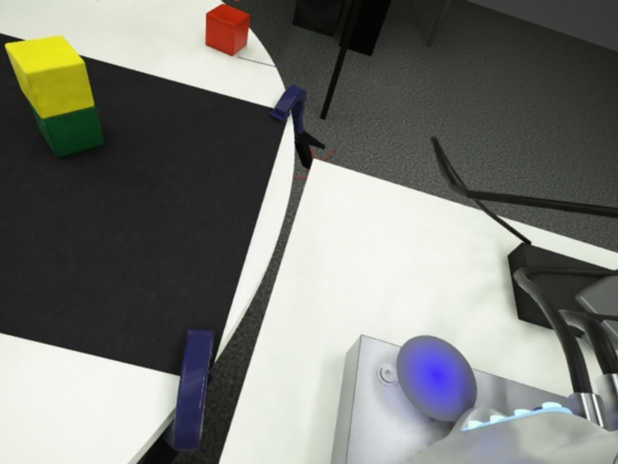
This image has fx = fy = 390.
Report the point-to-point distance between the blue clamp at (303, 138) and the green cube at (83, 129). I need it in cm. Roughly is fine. 31cm
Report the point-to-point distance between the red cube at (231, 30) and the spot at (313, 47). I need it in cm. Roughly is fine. 194cm
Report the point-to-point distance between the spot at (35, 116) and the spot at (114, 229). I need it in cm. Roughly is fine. 15cm
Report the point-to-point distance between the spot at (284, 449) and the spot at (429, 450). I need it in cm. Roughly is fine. 10cm
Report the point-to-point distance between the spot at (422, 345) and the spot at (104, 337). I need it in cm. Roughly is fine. 24cm
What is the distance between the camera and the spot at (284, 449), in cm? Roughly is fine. 28cm
